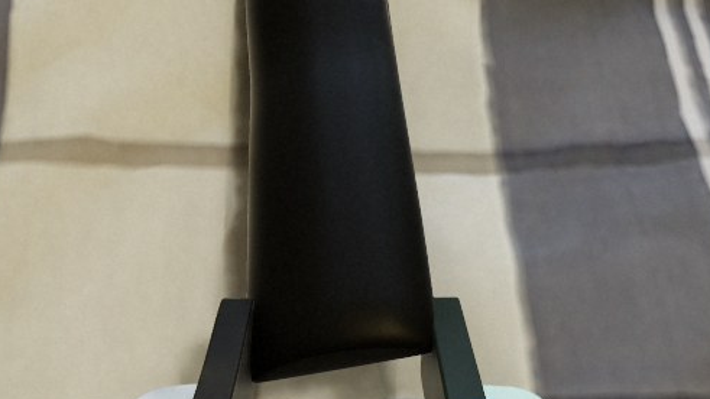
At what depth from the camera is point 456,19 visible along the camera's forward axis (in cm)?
25.8

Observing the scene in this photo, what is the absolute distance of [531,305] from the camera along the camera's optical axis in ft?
0.70

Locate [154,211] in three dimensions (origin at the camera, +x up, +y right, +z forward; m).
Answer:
(-0.004, -0.062, 0.227)

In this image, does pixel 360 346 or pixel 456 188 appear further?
pixel 456 188

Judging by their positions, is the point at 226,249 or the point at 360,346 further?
the point at 226,249

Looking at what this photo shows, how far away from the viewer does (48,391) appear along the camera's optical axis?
20.7 centimetres

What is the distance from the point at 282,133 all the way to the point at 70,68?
97 millimetres

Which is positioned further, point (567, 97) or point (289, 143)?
point (567, 97)

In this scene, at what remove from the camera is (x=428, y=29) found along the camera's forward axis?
10.11 inches

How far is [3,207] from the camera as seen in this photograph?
8.74 inches

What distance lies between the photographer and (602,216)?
0.744 ft

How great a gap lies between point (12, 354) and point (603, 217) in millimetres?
179

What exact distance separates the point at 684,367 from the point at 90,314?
167 millimetres

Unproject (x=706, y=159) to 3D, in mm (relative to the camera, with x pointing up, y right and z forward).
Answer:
(12, 109, 234)

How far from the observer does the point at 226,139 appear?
239 mm

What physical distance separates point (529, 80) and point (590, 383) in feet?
0.34

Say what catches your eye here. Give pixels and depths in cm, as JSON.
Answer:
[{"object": "black remote control", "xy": [353, 182], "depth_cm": 16.6}]

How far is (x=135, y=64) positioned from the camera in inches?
9.37
